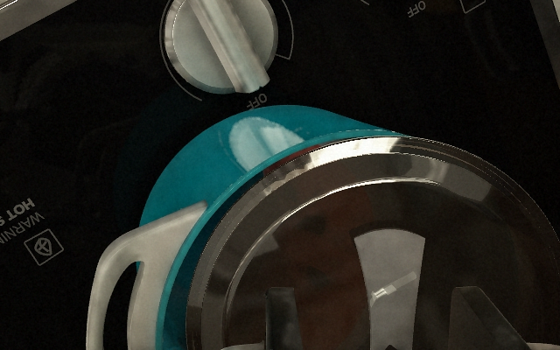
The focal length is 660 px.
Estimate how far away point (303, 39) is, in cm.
25.0
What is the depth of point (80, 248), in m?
0.242
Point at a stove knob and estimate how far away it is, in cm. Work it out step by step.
Location: (200, 52)
Opposite edges: (165, 46), (277, 46)
Apparent size = 277 - 165 = 112 px
Actual size ≈ 4.1 cm
Distance = focal length · actual size / apparent size = 660 · 4.1 / 112 = 24.2 cm
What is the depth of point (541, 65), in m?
0.286
